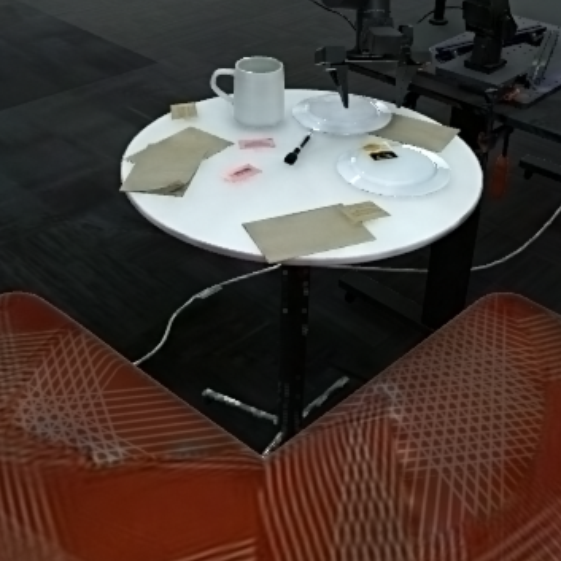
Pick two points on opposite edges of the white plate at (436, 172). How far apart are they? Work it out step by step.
True size ~ 18.6 cm
Opposite edges: (336, 170), (449, 170)
Size in the image = 449 - 336 = 113 px
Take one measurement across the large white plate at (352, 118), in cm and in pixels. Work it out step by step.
True size ~ 18.4 cm
Opposite edges: (292, 114), (390, 114)
Size in the image = 390 - 292 = 98 px
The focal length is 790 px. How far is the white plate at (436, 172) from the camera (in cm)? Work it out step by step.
Depth = focal length * true size / size in the image = 790 * 18.6 / 113 = 130.0 cm
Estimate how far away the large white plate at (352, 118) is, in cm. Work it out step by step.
Depth = focal length * true size / size in the image = 790 * 18.4 / 98 = 148.3 cm
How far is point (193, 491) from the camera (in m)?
1.063
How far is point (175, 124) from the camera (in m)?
1.452
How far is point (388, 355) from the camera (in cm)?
196.0
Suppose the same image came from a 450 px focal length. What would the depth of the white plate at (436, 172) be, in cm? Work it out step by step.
Depth = focal length * true size / size in the image = 450 * 18.6 / 113 = 74.1 cm
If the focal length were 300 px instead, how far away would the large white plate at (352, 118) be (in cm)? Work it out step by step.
Depth = focal length * true size / size in the image = 300 * 18.4 / 98 = 56.3 cm
